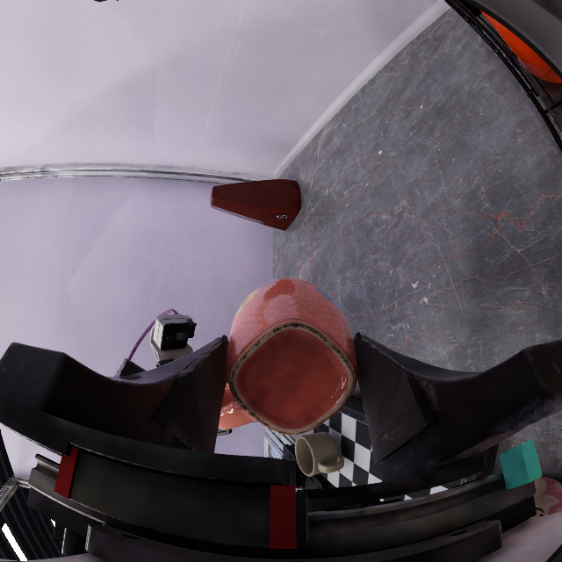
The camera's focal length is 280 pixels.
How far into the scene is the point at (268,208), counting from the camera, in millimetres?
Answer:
Roughly 606 millimetres from the viewpoint.
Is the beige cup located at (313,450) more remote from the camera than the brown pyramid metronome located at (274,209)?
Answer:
no
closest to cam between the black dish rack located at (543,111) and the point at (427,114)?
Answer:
Pretty sure it's the black dish rack located at (543,111).
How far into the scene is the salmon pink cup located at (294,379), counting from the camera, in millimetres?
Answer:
114 millimetres or so.
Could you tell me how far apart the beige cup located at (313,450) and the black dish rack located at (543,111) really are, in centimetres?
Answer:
Estimated: 46.1 centimetres.
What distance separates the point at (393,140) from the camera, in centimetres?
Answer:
The depth is 33.3 centimetres.
